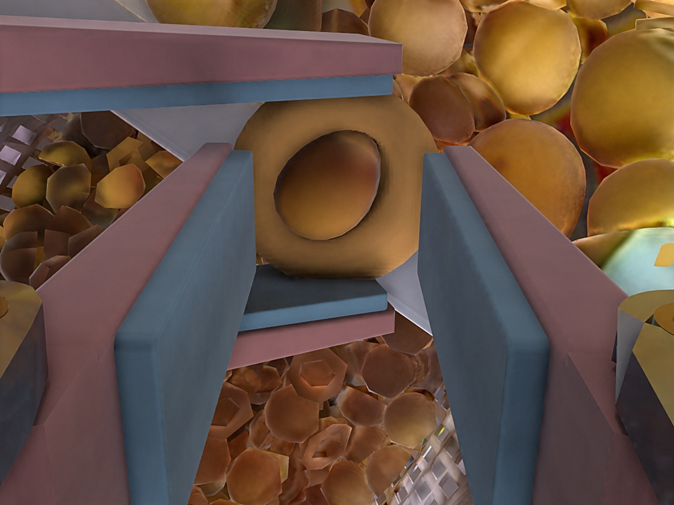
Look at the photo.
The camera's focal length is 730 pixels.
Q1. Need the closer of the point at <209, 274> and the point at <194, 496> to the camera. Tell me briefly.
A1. The point at <209, 274>, it seems.

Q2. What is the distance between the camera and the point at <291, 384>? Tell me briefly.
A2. It's 45 cm away.

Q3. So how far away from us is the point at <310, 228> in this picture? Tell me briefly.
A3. Its depth is about 12 cm.

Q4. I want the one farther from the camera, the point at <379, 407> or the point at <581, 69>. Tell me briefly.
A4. Looks like the point at <379, 407>.

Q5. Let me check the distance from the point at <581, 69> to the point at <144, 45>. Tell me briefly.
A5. Around 14 cm, point to point.

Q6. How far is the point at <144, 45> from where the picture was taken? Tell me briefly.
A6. About 10 cm from the camera.

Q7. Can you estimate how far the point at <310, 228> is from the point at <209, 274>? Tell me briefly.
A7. Around 5 cm.

